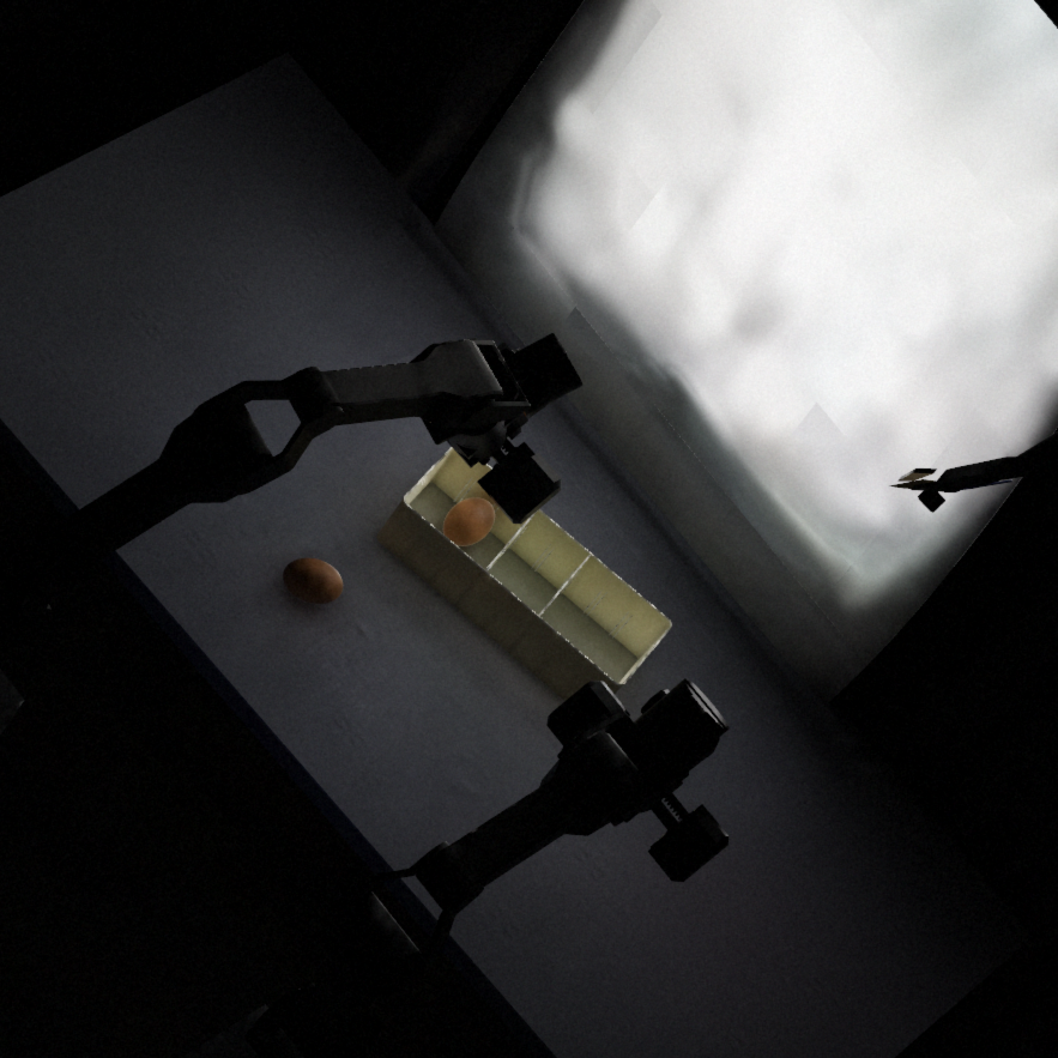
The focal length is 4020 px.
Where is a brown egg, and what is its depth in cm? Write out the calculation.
Location: (312, 572)
Endpoints: (283, 581), (342, 581)
Span in the image = 342 - 283 = 59 px
Physical span ~ 5.7 cm
Distance from the camera = focal length * physical span / span in the image = 4020 * 5.7 / 59 = 388.4 cm
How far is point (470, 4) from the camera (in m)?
4.367
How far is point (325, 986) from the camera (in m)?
3.359
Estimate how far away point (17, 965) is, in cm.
444.3
